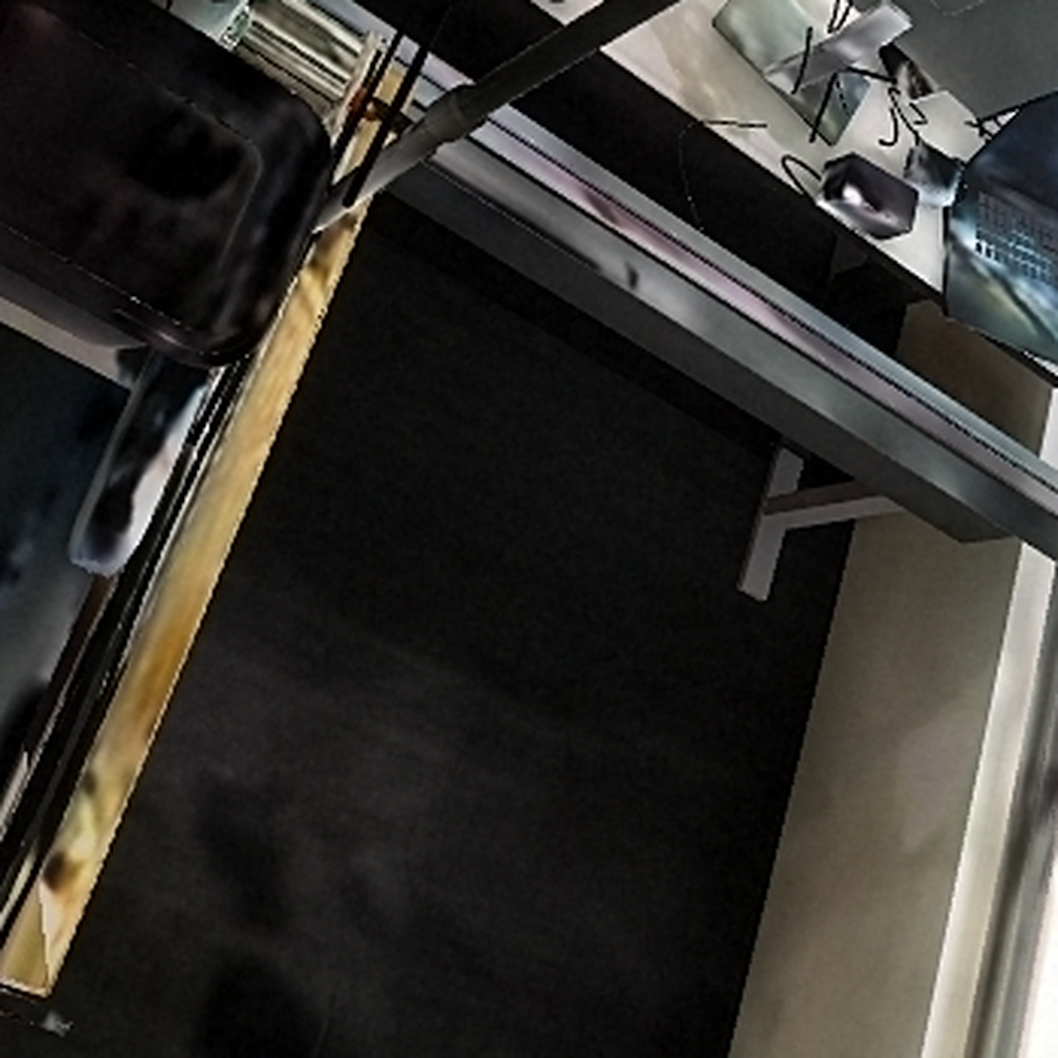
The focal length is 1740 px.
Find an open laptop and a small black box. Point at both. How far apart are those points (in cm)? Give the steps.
Open laptop: at (1004, 262), depth: about 249.3 cm
Small black box: at (877, 195), depth: about 230.1 cm
Gap across the image: about 23.2 cm
Depth gap = 249.3 - 230.1 = 19.2 cm
Distance = sqrt(gap across the image^2 + depth gap^2) = sqrt(23.2^2 + 19.2^2) = 30.1 cm
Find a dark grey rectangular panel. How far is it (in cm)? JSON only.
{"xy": [1056, 25], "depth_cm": 214.1}
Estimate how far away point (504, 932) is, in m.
2.722
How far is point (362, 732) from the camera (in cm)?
264.4
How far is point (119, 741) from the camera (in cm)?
168.5
